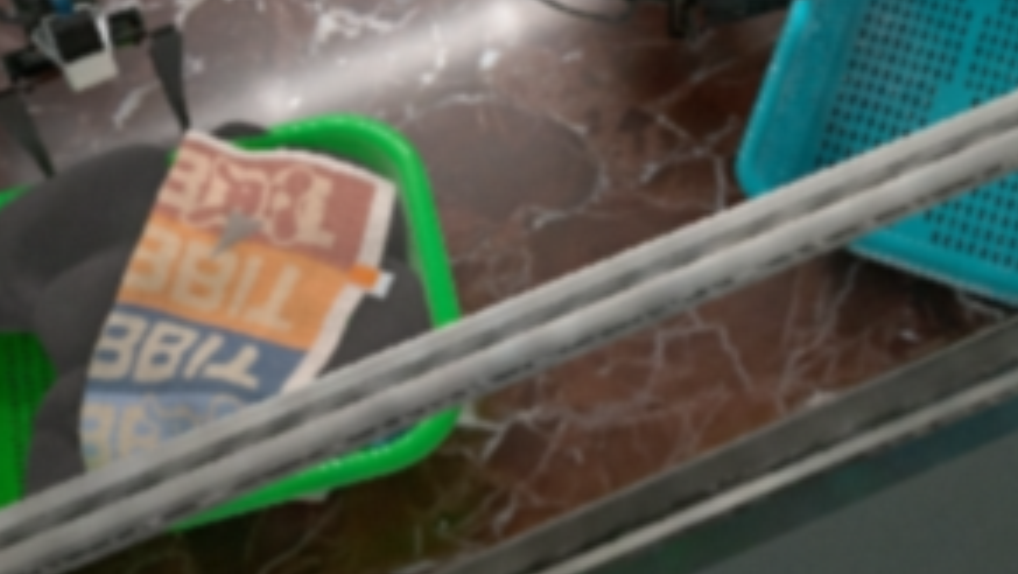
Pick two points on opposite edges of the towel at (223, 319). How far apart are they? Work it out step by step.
Real size ≈ 14.7 cm
Endpoints: (122, 279), (325, 360)
Size in the image = √((325 - 122)² + (360 - 279)²) = 219 px
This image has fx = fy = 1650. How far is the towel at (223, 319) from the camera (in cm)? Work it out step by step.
Distance = focal length · real size / size in the image = 1650 · 14.7 / 219 = 110.8 cm
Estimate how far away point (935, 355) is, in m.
1.193
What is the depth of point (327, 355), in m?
1.094
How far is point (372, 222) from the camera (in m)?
1.144
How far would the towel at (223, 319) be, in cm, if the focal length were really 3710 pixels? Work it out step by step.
Distance = focal length · real size / size in the image = 3710 · 14.7 / 219 = 249.0 cm
